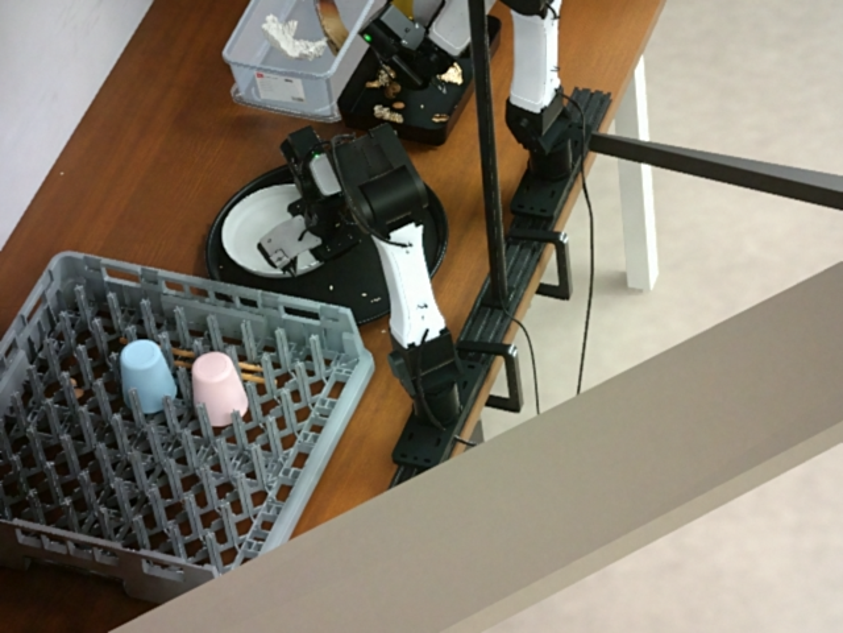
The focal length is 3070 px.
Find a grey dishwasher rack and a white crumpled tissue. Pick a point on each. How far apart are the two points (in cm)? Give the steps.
Grey dishwasher rack: at (146, 298), depth: about 447.1 cm
White crumpled tissue: at (285, 33), depth: about 482.0 cm
Gap in the image plane: about 45.8 cm
Depth gap = 482.0 - 447.1 = 34.9 cm
Straight-line distance = sqrt(gap in the image plane^2 + depth gap^2) = sqrt(45.8^2 + 34.9^2) = 57.6 cm
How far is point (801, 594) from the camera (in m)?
4.96
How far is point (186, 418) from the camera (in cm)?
433.9
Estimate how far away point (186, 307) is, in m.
4.44
